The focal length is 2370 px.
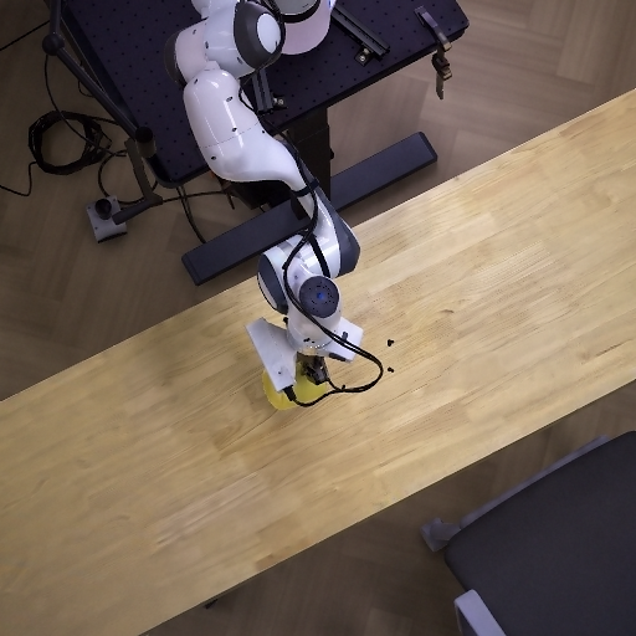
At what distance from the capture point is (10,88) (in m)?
5.392

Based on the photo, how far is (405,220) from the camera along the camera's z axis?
4526 mm

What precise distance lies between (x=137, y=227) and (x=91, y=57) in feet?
2.495

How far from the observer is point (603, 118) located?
180.70 inches

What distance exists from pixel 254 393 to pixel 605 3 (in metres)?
1.547

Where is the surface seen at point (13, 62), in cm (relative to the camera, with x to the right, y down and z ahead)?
(-69.5, -58.2, 541.4)

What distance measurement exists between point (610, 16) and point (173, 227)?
1115 mm

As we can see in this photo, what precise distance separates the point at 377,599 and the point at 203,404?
31.33 inches

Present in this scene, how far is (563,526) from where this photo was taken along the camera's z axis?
4568mm

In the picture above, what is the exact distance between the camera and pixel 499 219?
4.524m

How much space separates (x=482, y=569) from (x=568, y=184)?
755mm

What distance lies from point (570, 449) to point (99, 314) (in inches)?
41.98

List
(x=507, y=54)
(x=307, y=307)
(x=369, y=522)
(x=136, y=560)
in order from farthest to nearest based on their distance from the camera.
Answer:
(x=507, y=54), (x=369, y=522), (x=136, y=560), (x=307, y=307)

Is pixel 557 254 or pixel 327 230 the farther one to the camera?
pixel 557 254

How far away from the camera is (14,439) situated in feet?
14.419

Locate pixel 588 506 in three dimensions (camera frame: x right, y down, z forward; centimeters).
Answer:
(52.1, 36.3, 458.0)

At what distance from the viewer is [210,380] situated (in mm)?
4427

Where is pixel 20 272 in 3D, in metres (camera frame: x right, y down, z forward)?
(-0.657, -0.100, 5.244)

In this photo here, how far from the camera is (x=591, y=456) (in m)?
4.626

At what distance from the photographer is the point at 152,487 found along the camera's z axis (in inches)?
171.68

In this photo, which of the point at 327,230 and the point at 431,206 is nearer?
the point at 327,230

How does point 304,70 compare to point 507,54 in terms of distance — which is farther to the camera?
point 507,54

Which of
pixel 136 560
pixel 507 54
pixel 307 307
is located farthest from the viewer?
pixel 507 54
